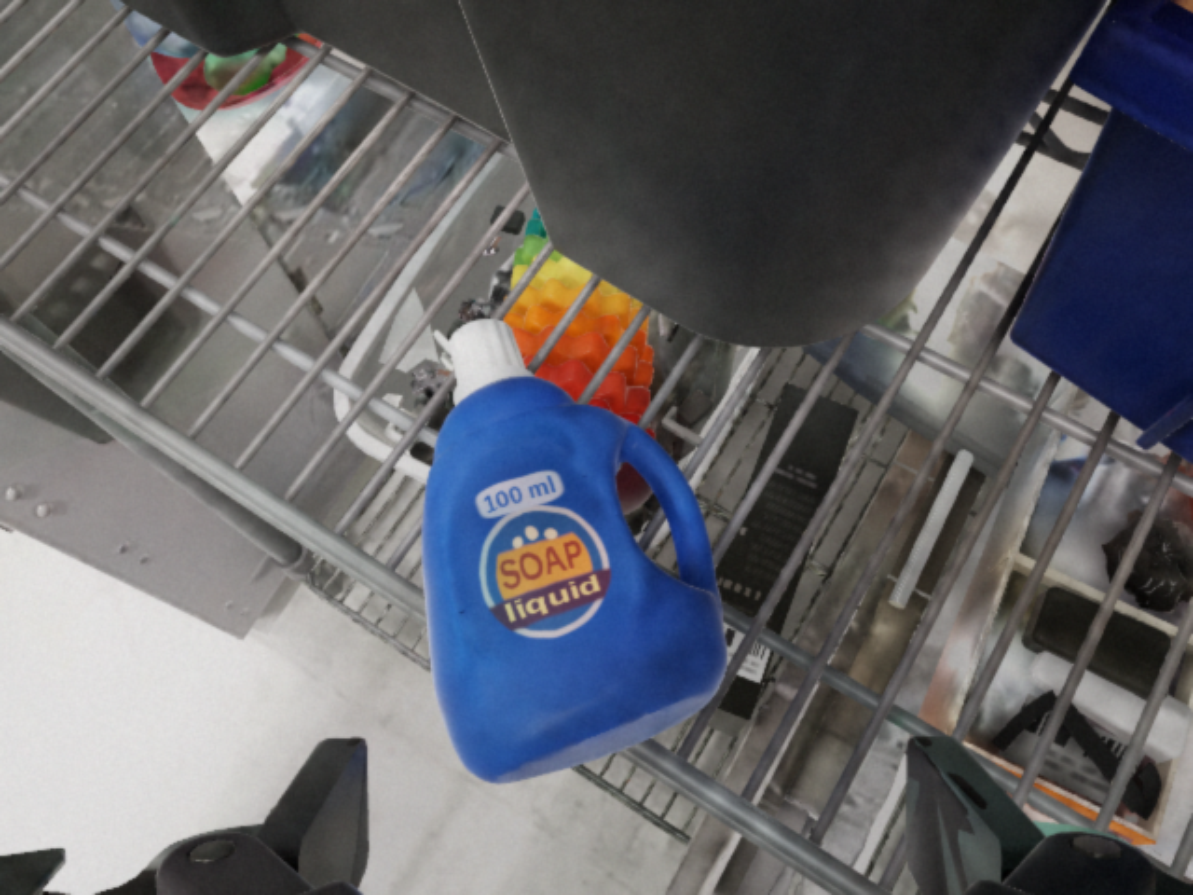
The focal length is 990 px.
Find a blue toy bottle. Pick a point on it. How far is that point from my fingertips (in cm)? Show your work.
Where the fingertips would meet: at (636, 767), depth ≈ 17.0 cm
Blue toy bottle: at (504, 569), depth ≈ 23.6 cm
Ahead = object depth - fingertip depth = 23.6 - 17.0 = 6.6 cm
Right of the fingertips ≈ -2.9 cm
Down from the fingertips ≈ -2.6 cm
Total distance = √(ahead² + right² + down²) = √(6.6² + (-2.9)² + (-2.6)²) = 7.7 cm
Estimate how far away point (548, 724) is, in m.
0.22
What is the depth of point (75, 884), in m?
0.95
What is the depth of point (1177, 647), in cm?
26.8
